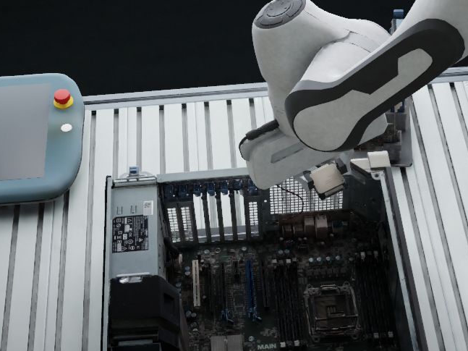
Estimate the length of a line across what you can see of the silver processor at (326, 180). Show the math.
Actual span ≈ 4.0 cm
Endpoints: (315, 186), (340, 174)
Span in pixels = √((340 - 315)² + (186 - 174)²) = 28 px
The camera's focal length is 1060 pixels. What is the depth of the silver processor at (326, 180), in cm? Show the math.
Distance = focal length · actual span / span in pixels = 1060 · 4.0 / 28 = 151.4 cm
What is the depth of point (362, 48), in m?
1.265
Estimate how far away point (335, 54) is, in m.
1.258
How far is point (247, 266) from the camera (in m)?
1.612
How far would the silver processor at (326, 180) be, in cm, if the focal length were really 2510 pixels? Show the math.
Distance = focal length · actual span / span in pixels = 2510 · 4.0 / 28 = 358.6 cm
